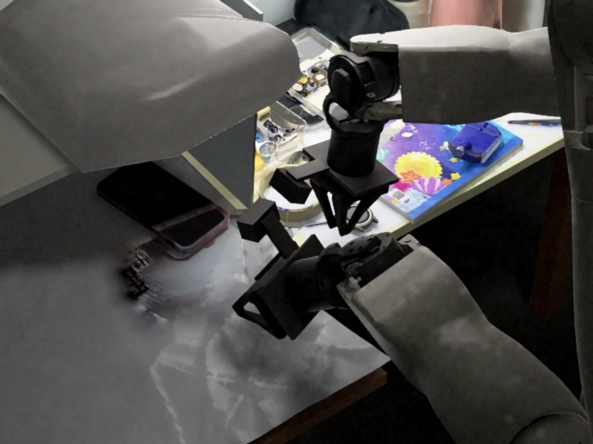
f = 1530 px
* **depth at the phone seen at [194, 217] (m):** 1.9
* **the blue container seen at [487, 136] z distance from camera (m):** 2.0
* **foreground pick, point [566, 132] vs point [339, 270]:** point [566, 132]
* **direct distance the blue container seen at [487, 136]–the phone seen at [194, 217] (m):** 0.4
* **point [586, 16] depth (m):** 1.1
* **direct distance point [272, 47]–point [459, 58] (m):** 0.2
